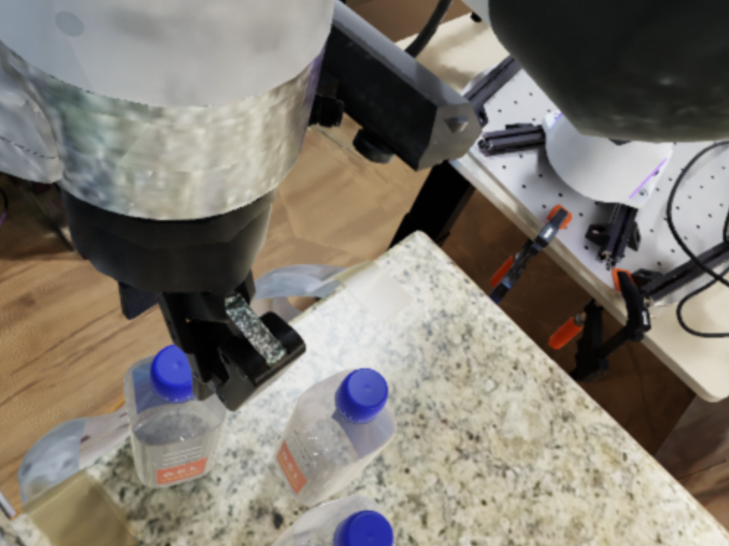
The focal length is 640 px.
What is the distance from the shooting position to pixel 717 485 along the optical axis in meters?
1.101

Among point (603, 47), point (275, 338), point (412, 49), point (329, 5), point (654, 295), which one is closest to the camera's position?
point (603, 47)

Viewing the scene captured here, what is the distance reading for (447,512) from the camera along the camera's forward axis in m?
0.552

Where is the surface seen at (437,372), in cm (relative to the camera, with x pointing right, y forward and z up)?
(7.1, 62.2, -9.7)

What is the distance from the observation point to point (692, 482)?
47.09 inches

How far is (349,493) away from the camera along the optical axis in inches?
21.22

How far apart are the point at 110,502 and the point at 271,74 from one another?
1.448 ft

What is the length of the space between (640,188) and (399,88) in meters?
0.721

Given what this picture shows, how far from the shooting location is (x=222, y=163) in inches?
6.61

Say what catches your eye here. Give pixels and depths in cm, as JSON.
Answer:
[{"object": "clear bottle", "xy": [157, 454], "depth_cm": 41.5}]

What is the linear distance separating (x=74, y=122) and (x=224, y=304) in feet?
0.354

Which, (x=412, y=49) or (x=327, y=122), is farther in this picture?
(x=412, y=49)

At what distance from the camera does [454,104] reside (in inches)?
9.17

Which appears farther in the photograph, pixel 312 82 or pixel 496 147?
pixel 496 147

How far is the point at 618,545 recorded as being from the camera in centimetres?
57.5

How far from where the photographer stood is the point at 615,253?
842 millimetres

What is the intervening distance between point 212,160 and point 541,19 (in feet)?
0.283

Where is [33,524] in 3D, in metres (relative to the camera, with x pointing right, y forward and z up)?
(-0.243, 0.470, -0.185)
